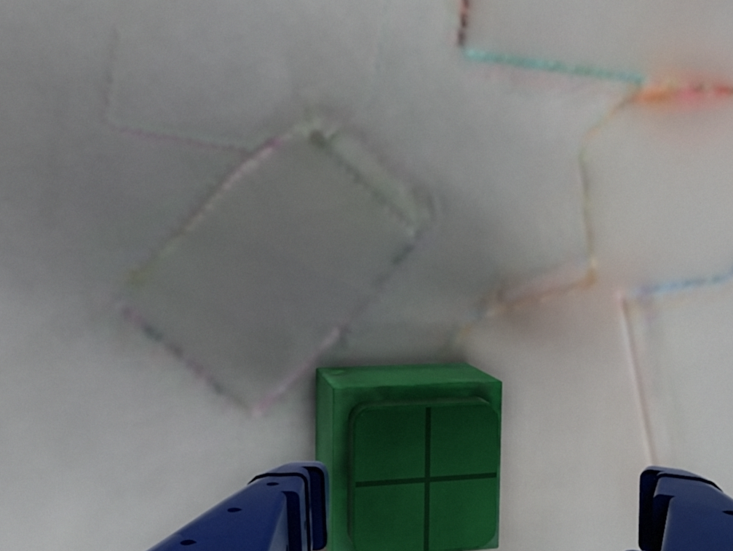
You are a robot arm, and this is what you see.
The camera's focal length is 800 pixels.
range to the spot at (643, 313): 174 mm
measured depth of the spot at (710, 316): 178 mm
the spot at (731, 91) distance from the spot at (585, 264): 51 mm
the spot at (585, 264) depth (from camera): 170 mm
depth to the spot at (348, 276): 159 mm
